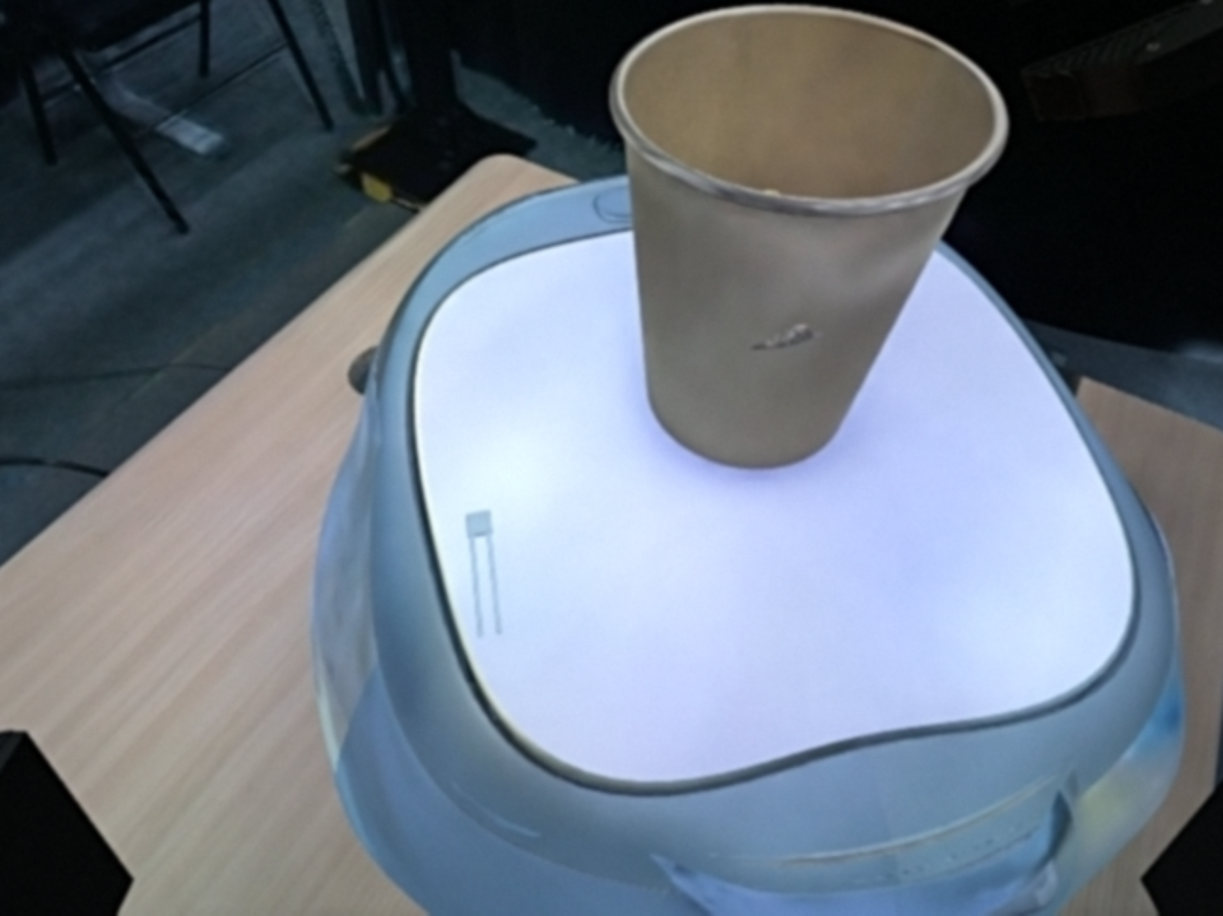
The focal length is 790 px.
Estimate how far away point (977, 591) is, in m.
0.173
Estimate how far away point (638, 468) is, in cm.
19.0
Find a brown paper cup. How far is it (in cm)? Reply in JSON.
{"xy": [717, 116], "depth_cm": 17.8}
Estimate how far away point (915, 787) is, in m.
0.151
